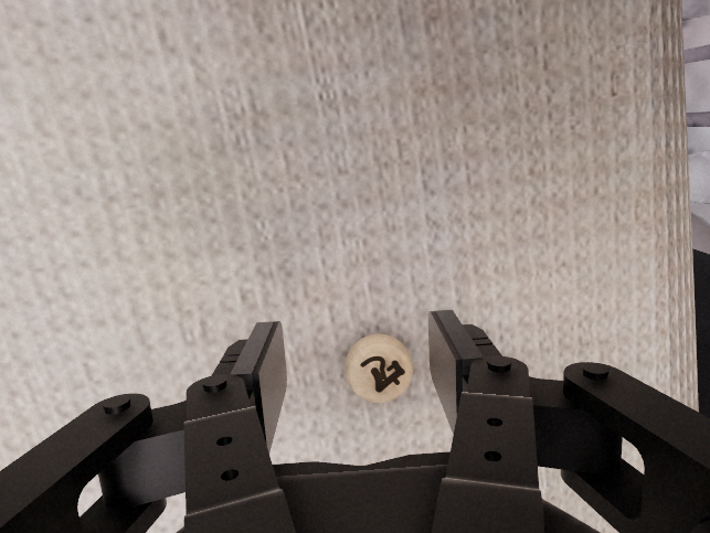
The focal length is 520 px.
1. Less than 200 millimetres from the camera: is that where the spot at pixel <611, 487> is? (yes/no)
yes
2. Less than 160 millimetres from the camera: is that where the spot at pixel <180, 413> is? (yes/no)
yes
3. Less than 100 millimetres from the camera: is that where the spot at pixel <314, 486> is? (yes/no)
yes
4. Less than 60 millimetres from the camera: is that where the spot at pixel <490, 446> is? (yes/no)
no
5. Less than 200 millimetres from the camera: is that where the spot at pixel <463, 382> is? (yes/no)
yes
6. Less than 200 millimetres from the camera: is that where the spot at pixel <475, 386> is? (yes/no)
yes
